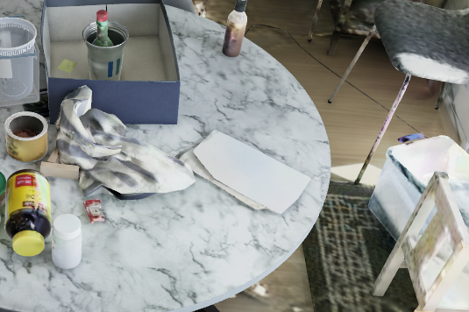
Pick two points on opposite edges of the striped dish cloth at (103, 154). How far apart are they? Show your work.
Actual size ≈ 26.4 cm
Opposite edges: (57, 119), (156, 196)
Size in pixels = √((156 - 57)² + (196 - 119)²) = 125 px
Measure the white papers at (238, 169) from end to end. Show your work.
Actual size ≈ 25.6 cm
Opposite edges: (190, 145), (296, 200)
Size in pixels = √((296 - 190)² + (200 - 145)²) = 119 px
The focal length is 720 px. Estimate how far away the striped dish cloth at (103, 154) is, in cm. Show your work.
Distance from the camera = focal length × actual size / size in pixels = 720 × 26.4 / 125 = 152.1 cm
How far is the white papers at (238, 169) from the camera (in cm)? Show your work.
Distance from the camera = focal length × actual size / size in pixels = 720 × 25.6 / 119 = 154.9 cm
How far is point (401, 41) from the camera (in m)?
2.396
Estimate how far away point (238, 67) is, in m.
1.731
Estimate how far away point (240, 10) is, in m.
1.666
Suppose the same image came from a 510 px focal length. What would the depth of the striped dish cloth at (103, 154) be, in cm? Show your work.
Distance from the camera = focal length × actual size / size in pixels = 510 × 26.4 / 125 = 107.7 cm
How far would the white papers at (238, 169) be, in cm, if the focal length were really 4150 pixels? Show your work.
Distance from the camera = focal length × actual size / size in pixels = 4150 × 25.6 / 119 = 892.8 cm
